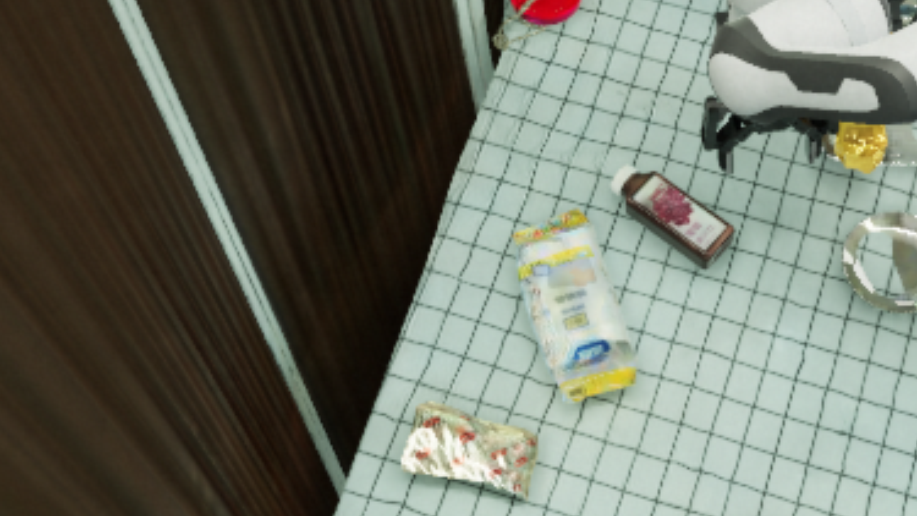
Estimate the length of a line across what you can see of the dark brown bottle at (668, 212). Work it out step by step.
True size ≈ 14.3 cm
Edge pixels: (626, 181), (723, 252)
Apparent size = √((723 − 626)² + (252 − 181)²) = 120 px
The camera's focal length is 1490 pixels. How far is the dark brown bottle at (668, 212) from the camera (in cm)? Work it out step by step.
Depth = focal length × true size / apparent size = 1490 × 14.3 / 120 = 177.6 cm
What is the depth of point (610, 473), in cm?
162.6
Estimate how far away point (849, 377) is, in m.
1.681
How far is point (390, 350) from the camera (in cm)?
214.6
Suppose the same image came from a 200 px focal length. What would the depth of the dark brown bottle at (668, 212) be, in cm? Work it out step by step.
Depth = focal length × true size / apparent size = 200 × 14.3 / 120 = 23.8 cm
